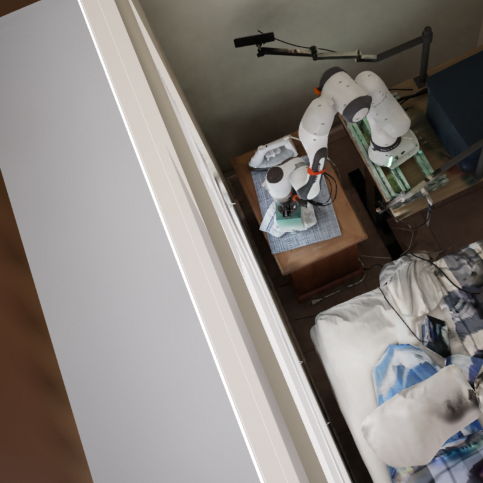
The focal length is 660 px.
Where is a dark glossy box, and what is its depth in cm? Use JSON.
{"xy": [435, 334], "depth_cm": 272.7}
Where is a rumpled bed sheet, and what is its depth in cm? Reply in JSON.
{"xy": [423, 287], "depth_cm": 283.9}
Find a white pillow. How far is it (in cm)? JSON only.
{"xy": [422, 420], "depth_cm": 244.4}
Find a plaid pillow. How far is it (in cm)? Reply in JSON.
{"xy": [443, 479], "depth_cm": 251.1}
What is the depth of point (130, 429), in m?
1.364
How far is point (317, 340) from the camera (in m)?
2.859
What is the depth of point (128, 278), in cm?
146.6
